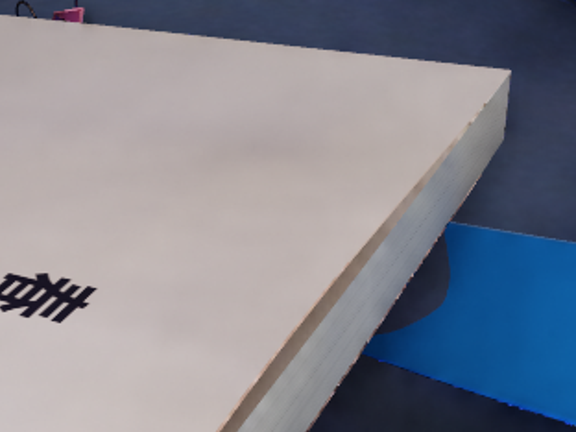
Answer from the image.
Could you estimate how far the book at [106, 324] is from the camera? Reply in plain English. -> Its depth is about 0.138 metres.
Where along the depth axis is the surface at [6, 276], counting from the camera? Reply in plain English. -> Depth: 0.149 metres.
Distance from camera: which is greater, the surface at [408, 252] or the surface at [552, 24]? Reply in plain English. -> The surface at [552, 24] lies farther out.
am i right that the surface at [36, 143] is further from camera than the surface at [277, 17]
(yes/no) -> no
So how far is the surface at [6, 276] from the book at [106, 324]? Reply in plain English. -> They're about 0.021 metres apart.
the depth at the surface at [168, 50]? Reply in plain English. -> Looks like 0.248 metres.
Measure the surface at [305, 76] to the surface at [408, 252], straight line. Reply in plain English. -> approx 0.063 metres
